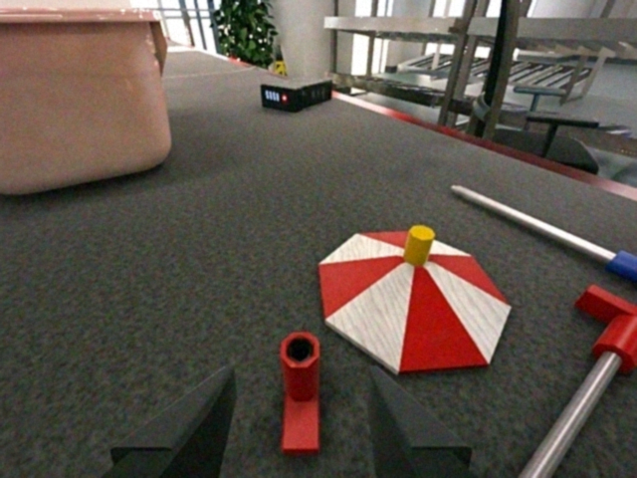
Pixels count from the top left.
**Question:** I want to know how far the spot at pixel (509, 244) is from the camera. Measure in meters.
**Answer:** About 0.225 m.

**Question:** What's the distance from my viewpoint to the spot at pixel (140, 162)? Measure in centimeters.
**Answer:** About 30.6 cm.

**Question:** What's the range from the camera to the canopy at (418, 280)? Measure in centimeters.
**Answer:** About 16.1 cm.

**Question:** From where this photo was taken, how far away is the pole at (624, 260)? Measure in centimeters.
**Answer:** About 19.0 cm.

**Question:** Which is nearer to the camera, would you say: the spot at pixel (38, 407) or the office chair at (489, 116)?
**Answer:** The spot at pixel (38, 407).

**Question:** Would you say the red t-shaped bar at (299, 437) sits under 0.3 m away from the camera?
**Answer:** Yes.

